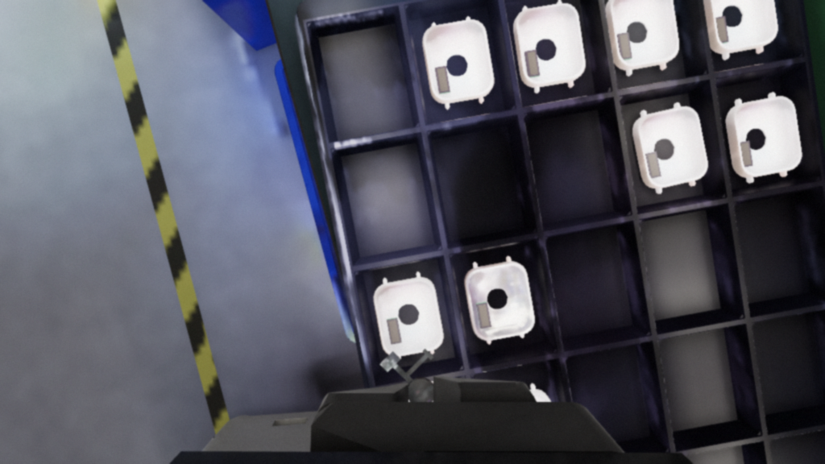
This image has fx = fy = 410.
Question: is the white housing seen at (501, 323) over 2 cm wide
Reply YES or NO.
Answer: YES

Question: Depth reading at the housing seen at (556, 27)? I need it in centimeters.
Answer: 25.3 cm

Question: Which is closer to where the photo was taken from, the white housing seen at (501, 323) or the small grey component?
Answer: The small grey component

